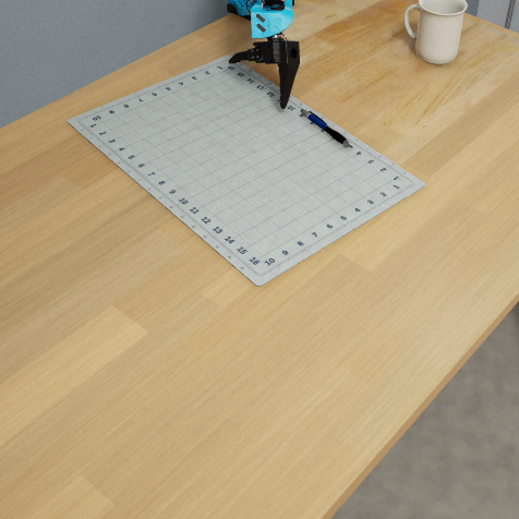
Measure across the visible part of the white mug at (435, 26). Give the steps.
Actual size ≈ 10.5 cm
Opposite edges: (403, 20), (461, 32)
Size in the image = √((461 - 403)² + (32 - 20)²) = 59 px
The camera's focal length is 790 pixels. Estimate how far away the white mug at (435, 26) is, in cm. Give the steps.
Depth = focal length × actual size / size in the image = 790 × 10.5 / 59 = 140.6 cm
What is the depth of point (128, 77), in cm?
128.0
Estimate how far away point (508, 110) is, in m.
1.270
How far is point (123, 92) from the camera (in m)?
1.251
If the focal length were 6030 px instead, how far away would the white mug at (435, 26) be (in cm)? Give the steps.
Depth = focal length × actual size / size in the image = 6030 × 10.5 / 59 = 1073.1 cm
